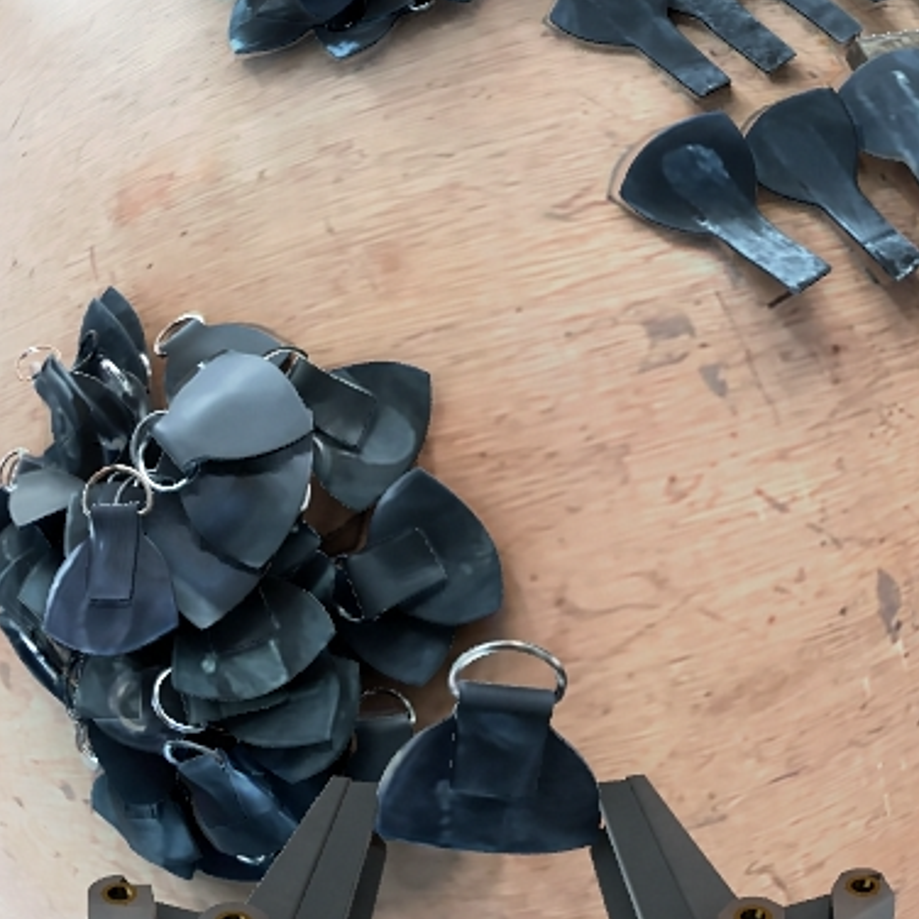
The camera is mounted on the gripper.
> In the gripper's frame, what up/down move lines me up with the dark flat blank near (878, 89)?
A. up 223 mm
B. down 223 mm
A.
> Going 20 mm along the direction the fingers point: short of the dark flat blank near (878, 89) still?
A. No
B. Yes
B.
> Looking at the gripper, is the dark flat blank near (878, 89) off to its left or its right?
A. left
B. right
B.
